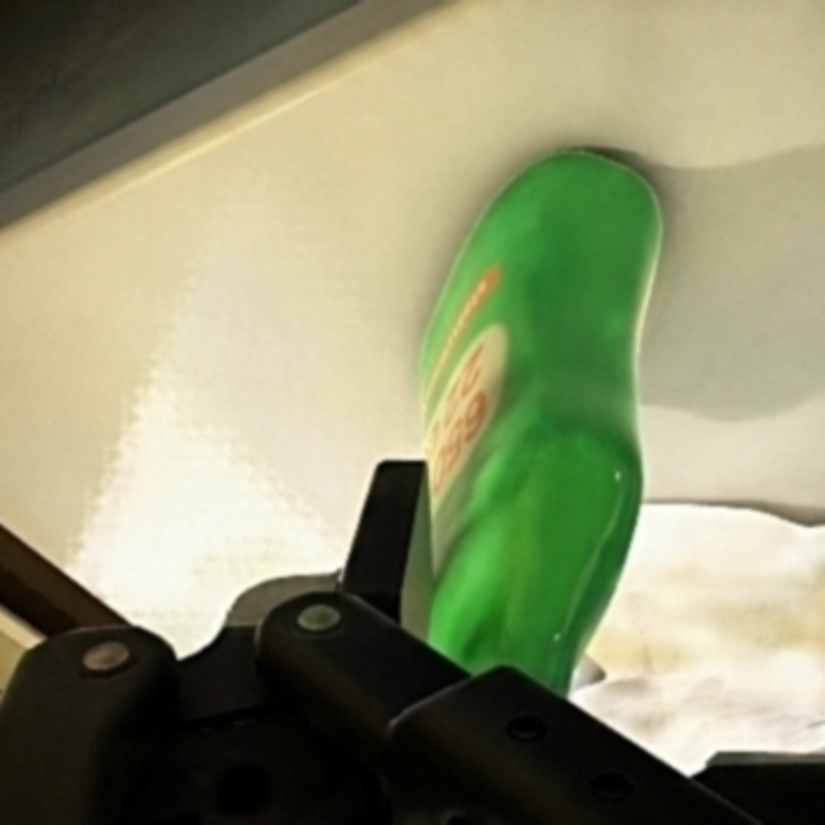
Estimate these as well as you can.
Q1. How much further along its pointing direction must the tool tip go to reach the level of point <592, 519> (inches)? A rough figure will do. Write numbers in words.
A1. Three inches

Q2. To point the jaws dead-on at point <592, 519>, how much should they move horizontally and vertically in the gripper's frame (inches)? A rough figure will do. Write numbers in words.
A2. One inch left, two inches down

Q3. How far should you strafe to line up with point <289, 294> (inches)? A rough figure will do. Write numbers in words.
A3. Four inches left

